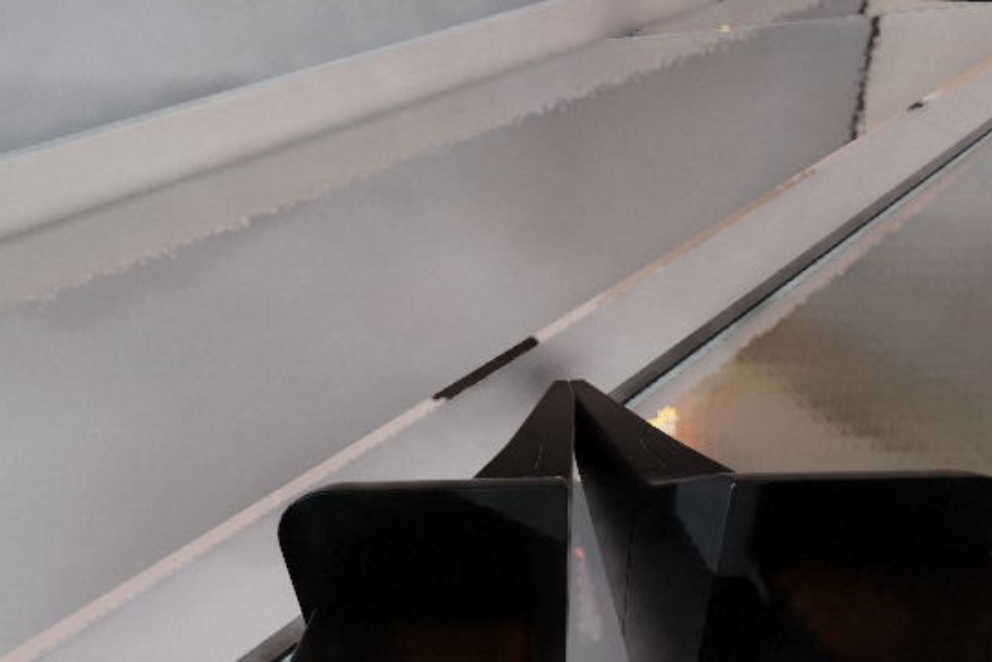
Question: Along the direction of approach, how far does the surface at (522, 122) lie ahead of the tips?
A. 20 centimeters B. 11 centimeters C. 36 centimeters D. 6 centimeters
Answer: A.

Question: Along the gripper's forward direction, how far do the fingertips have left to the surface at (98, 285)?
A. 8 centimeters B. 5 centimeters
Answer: A.

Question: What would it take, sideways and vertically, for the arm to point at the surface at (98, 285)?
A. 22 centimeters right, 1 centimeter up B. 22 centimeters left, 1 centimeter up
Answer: B.

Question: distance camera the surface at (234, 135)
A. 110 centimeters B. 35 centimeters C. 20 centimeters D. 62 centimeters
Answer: B.

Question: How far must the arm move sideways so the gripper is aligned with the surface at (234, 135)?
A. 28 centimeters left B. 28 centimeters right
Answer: A.

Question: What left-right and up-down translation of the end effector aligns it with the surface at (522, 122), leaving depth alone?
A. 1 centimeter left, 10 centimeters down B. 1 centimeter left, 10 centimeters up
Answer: B.

